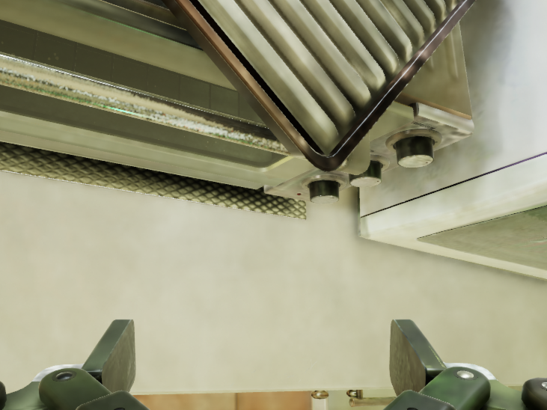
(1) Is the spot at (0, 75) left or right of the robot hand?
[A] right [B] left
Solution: B
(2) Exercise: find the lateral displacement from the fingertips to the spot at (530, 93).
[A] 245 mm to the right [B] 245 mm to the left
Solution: A
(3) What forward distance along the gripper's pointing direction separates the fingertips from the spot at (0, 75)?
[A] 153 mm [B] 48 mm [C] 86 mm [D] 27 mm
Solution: C
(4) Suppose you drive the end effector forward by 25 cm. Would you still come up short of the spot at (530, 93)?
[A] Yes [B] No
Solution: A
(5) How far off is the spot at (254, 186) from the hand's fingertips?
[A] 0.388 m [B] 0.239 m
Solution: A
